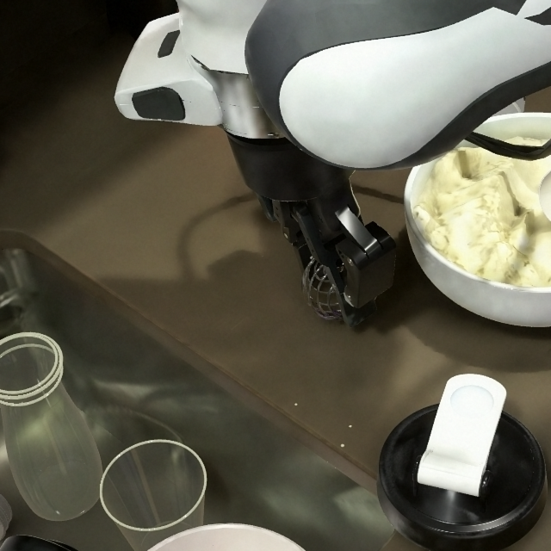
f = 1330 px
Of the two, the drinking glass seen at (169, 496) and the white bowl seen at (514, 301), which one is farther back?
The drinking glass lies farther out.
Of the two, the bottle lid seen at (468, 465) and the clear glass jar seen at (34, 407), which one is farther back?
The clear glass jar lies farther out.
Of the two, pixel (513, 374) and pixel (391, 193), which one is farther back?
Pixel (391, 193) lies farther out.
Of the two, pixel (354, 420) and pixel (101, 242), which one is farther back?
Pixel (101, 242) lies farther out.
